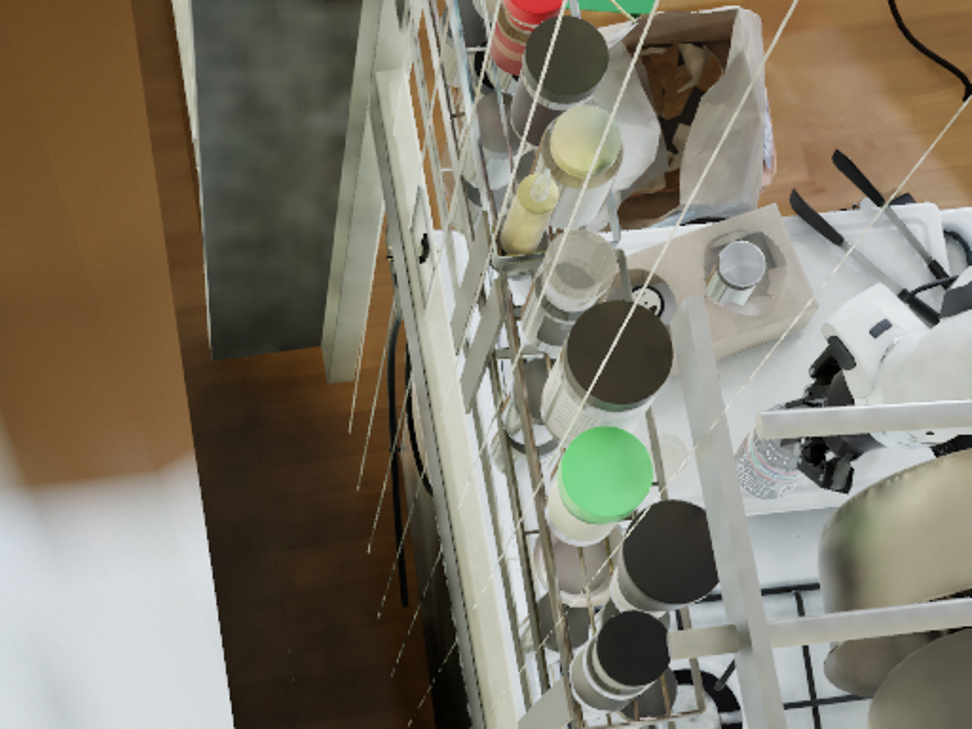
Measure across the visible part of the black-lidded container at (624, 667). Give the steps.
Actual size ≈ 4.3 cm
Edge pixels: (593, 636), (646, 688)
Apparent size = √((646 - 593)² + (688 - 636)²) = 74 px
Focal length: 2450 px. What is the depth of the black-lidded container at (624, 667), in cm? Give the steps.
Distance = focal length × actual size / apparent size = 2450 × 4.3 / 74 = 142.4 cm
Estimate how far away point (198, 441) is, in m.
3.254
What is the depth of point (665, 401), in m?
2.330
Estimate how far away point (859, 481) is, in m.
2.324
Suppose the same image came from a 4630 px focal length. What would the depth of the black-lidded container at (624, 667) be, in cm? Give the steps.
Distance = focal length × actual size / apparent size = 4630 × 4.3 / 74 = 269.0 cm
